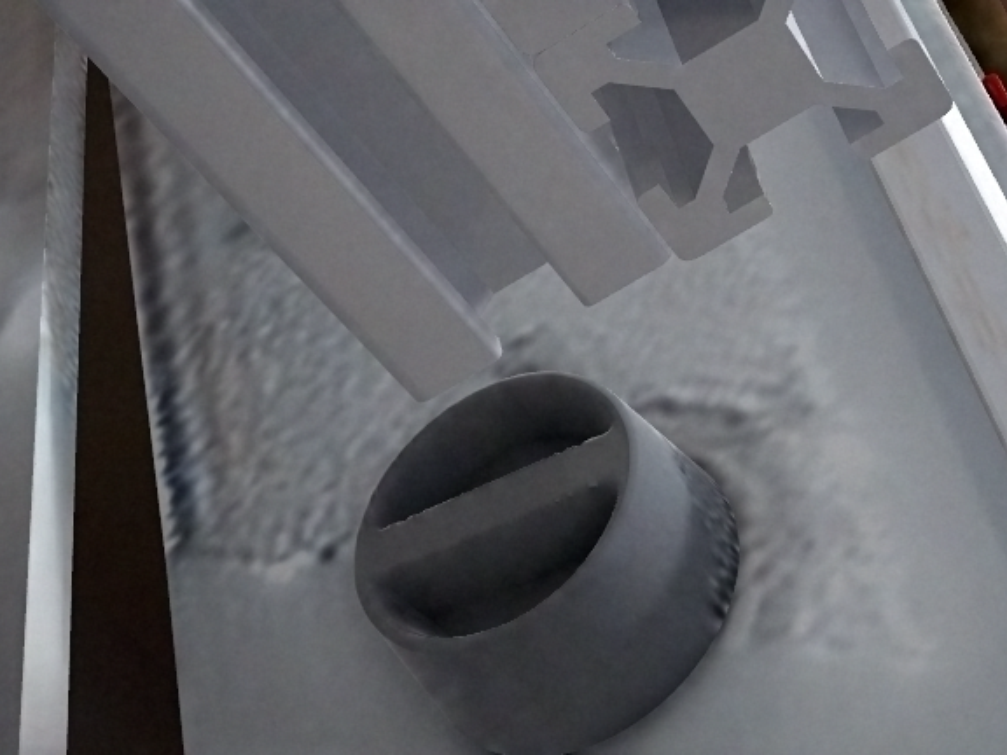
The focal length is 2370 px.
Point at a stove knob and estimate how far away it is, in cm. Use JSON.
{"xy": [518, 525], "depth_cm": 24.7}
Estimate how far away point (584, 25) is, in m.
0.138
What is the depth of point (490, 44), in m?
0.138
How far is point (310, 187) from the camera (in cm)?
14.2
